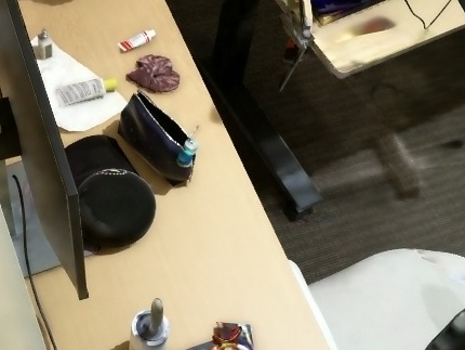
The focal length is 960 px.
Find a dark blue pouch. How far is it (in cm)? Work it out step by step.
Pixel: (159, 143)
Edges: (124, 108), (193, 171)
Span in pixels = √((193 - 124)² + (171 - 108)²) = 93 px
Real span ≈ 19.3 cm
Distance from the camera = focal length · real span / span in pixels = 960 · 19.3 / 93 = 199.2 cm
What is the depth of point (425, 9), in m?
2.30
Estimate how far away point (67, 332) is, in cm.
174.4
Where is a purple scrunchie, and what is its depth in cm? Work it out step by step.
Pixel: (144, 73)
Edges: (137, 66), (179, 81)
Span in pixels = √((179 - 137)² + (81 - 66)²) = 45 px
Real span ≈ 9.8 cm
Distance from the camera = focal length · real span / span in pixels = 960 · 9.8 / 45 = 209.1 cm
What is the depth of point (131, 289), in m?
1.80
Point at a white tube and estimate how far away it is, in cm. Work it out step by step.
Pixel: (92, 90)
Edges: (58, 96), (104, 86)
Span in pixels = √((104 - 58)² + (96 - 86)²) = 47 px
Real span ≈ 10.1 cm
Distance from the camera = focal length · real span / span in pixels = 960 · 10.1 / 47 = 206.3 cm
